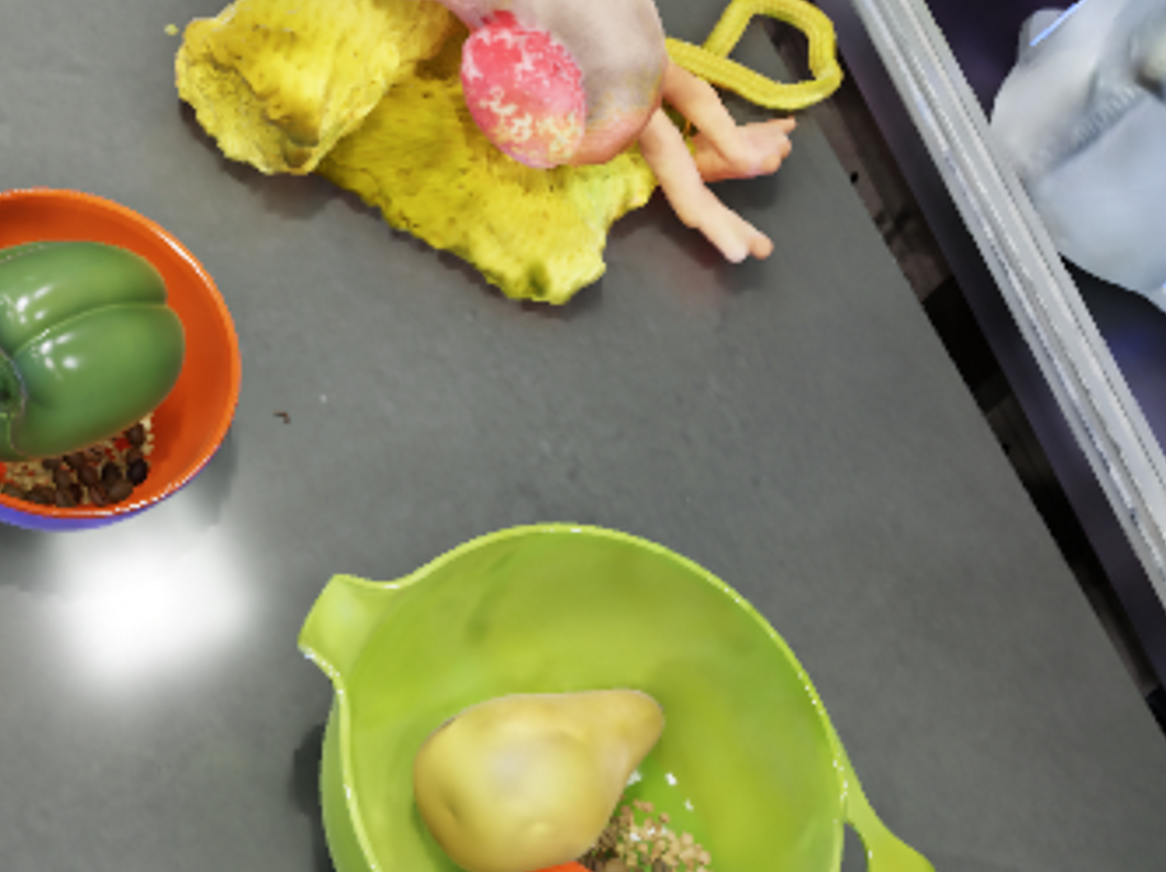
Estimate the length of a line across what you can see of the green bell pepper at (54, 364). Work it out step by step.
True size ~ 7.7 cm
Opposite edges: (54, 241), (54, 457)
Apparent size = 457 - 241 = 216 px
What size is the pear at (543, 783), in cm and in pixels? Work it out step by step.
True size ~ 7.8 cm
Opposite edges: (413, 790), (629, 780)
Apparent size = sqrt((629 - 413)**2 + (790 - 780)**2) = 216 px
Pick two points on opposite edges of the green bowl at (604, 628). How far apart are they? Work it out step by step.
True size ~ 19.7 cm
Opposite edges: (322, 788), (864, 794)
Apparent size = sqrt((864 - 322)**2 + (794 - 788)**2) = 542 px
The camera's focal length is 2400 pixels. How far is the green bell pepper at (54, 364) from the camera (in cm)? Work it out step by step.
Distance from the camera = focal length * true size / apparent size = 2400 * 7.7 / 216 = 85.6 cm
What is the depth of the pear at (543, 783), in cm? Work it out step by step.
Distance from the camera = focal length * true size / apparent size = 2400 * 7.8 / 216 = 86.7 cm
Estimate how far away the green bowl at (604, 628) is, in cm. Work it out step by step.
Distance from the camera = focal length * true size / apparent size = 2400 * 19.7 / 542 = 87.2 cm
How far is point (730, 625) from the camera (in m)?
0.878
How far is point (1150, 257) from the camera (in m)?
1.182
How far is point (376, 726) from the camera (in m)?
0.883
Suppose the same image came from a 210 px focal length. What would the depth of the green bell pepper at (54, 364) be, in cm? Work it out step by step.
Distance from the camera = focal length * true size / apparent size = 210 * 7.7 / 216 = 7.5 cm
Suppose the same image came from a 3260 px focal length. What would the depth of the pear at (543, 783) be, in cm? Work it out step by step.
Distance from the camera = focal length * true size / apparent size = 3260 * 7.8 / 216 = 117.7 cm
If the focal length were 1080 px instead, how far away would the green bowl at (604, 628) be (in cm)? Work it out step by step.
Distance from the camera = focal length * true size / apparent size = 1080 * 19.7 / 542 = 39.3 cm
